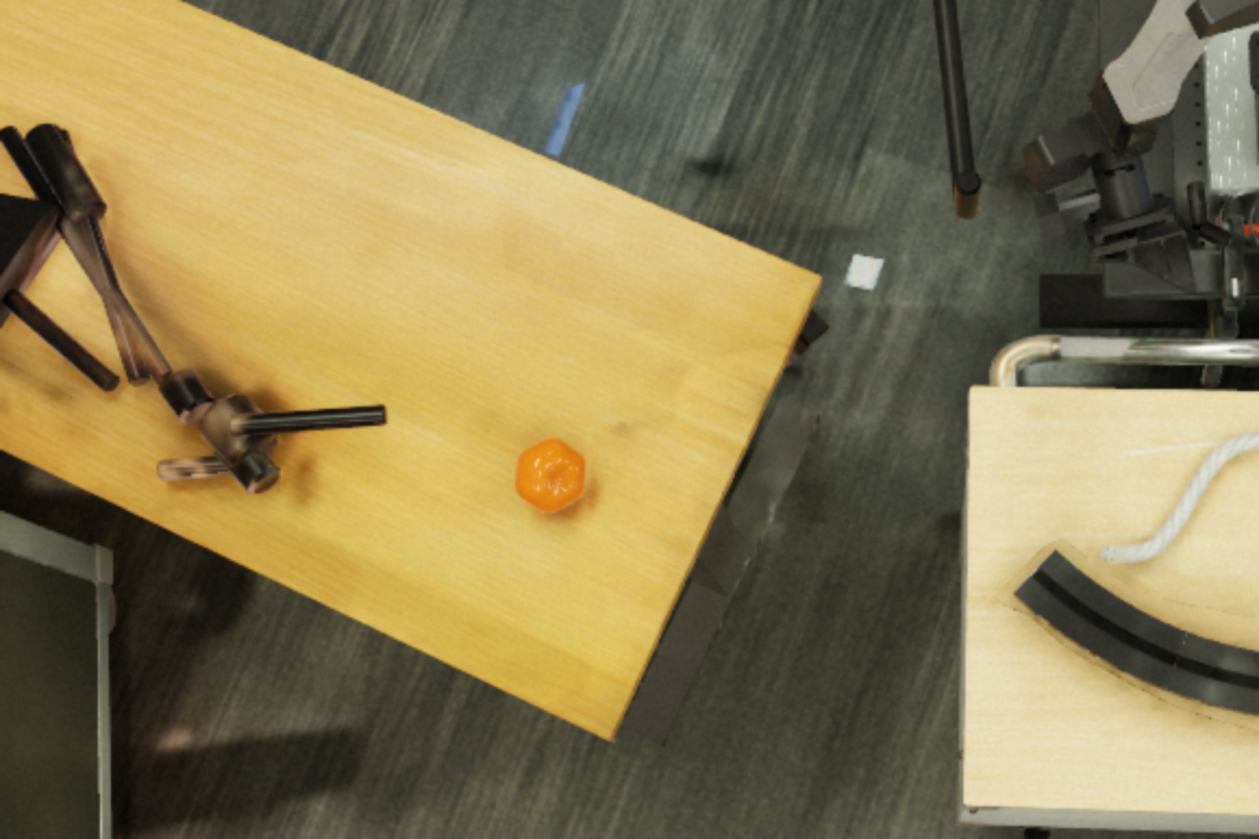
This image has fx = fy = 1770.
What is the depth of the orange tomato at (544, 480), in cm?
206.5
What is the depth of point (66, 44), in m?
2.291
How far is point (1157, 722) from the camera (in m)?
1.840
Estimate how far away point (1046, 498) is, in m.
1.903
